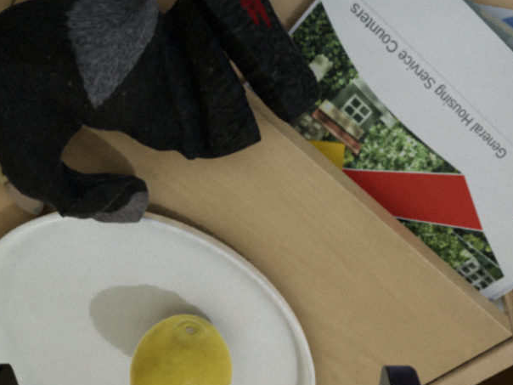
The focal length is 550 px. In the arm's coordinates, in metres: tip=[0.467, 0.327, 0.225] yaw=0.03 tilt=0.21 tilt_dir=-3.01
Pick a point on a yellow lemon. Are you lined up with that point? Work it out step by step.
Yellow lemon: pixel (190, 352)
Where the gripper would land: (300, 109)
Error right in the image ≈ -0.058 m
Error up in the image ≈ -0.150 m
Image right, in the arm's axes = (cos(yaw), sin(yaw)) = (cos(0.03), sin(0.03)) = (1.000, 0.030)
Image up, in the arm's axes = (-sin(yaw), cos(yaw)) = (-0.030, 1.000)
Move = error right · image right + error up · image up = -0.058 · (1.000, 0.030) + (-0.150) · (-0.030, 1.000) = (-0.054, -0.152) m
Goal = tip + move = (0.467, 0.327) + (-0.054, -0.152) = (0.413, 0.175) m
Length of the move = √((-0.054)² + (-0.152)²) = 0.161 m
Lined up (within 0.02 m)? 0.161 ≥ 0.02, so no
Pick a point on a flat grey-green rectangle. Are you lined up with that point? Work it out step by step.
Flat grey-green rectangle: pixel (509, 34)
Where the gripper would land: (300, 109)
Error right in the image ≈ 0.101 m
Error up in the image ≈ 0.030 m
Image right, in the arm's axes = (cos(yaw), sin(yaw)) = (cos(0.03), sin(0.03)) = (1.000, 0.030)
Image up, in the arm's axes = (-sin(yaw), cos(yaw)) = (-0.030, 1.000)
Move = error right · image right + error up · image up = 0.101 · (1.000, 0.030) + 0.030 · (-0.030, 1.000) = (0.100, 0.033) m
Goal = tip + move = (0.467, 0.327) + (0.100, 0.033) = (0.567, 0.360) m
Length of the move = √(0.100² + 0.033²) = 0.105 m
Lined up (within 0.02 m)? 0.105 ≥ 0.02, so no
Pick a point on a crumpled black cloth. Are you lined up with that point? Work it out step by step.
Crumpled black cloth: pixel (48, 40)
Where the gripper would land: (300, 109)
Error right in the image ≈ -0.120 m
Error up in the image ≈ 0.033 m
Image right, in the arm's axes = (cos(yaw), sin(yaw)) = (cos(0.03), sin(0.03)) = (1.000, 0.030)
Image up, in the arm's axes = (-sin(yaw), cos(yaw)) = (-0.030, 1.000)
Move = error right · image right + error up · image up = -0.120 · (1.000, 0.030) + 0.033 · (-0.030, 1.000) = (-0.121, 0.029) m
Goal = tip + move = (0.467, 0.327) + (-0.121, 0.029) = (0.346, 0.356) m
Length of the move = √((-0.121)² + 0.029²) = 0.124 m
Lined up (within 0.02 m)? 0.124 ≥ 0.02, so no
